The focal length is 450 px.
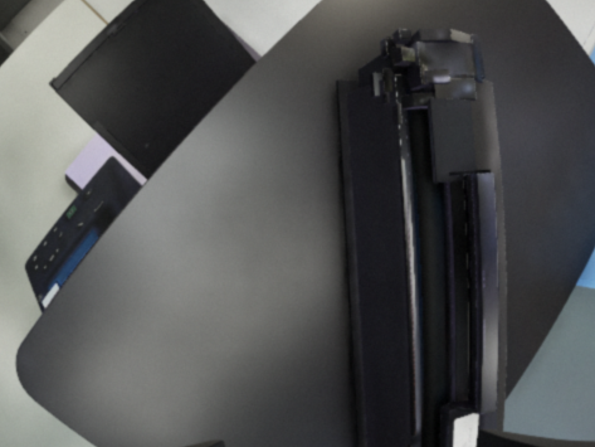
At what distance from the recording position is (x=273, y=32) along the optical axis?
1.551 feet

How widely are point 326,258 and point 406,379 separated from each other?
7.5 cm

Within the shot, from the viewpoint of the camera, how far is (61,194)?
0.427 m

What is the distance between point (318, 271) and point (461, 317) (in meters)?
0.080

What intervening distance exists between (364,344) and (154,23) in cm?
22.8

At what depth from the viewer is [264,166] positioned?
0.737ft

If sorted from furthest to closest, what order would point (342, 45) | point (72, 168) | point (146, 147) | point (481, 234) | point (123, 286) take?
1. point (72, 168)
2. point (146, 147)
3. point (342, 45)
4. point (123, 286)
5. point (481, 234)

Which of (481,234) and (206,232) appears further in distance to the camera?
(206,232)

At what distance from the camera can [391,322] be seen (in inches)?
8.08

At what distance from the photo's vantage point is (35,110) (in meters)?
0.414

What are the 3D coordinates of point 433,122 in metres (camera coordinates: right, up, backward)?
(0.056, 0.041, -0.174)

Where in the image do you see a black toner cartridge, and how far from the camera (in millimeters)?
[411,390], 195 millimeters

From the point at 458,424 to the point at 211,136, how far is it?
182mm

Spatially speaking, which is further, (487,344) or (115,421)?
(115,421)

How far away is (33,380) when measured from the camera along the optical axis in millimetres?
199

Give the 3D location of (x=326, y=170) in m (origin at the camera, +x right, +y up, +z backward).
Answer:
(0.015, 0.028, -0.233)

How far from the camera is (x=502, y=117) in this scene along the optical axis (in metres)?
0.260

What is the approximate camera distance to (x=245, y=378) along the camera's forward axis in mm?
227
